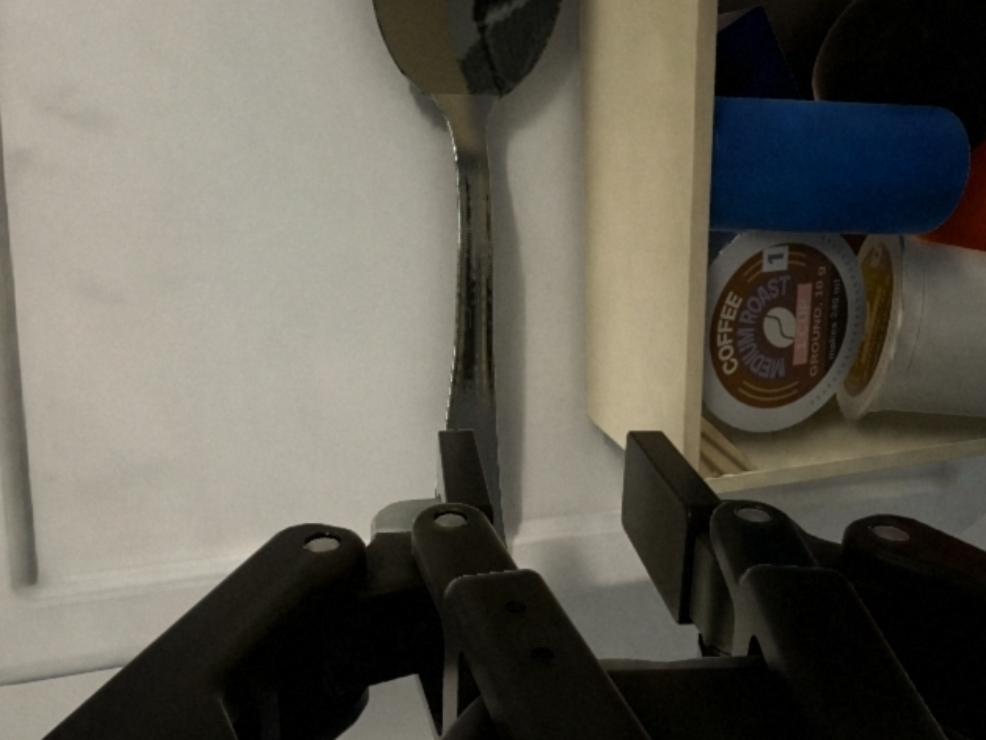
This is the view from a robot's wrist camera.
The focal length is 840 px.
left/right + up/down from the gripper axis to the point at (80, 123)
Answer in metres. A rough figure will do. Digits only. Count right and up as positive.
-0.10, 0.07
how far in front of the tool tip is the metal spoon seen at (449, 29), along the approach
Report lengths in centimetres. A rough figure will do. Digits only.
6
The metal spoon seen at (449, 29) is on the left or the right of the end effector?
left
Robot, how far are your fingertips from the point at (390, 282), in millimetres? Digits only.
70
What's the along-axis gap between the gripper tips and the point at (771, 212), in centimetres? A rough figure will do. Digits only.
2
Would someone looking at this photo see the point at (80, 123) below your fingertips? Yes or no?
no
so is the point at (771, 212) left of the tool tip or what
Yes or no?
no
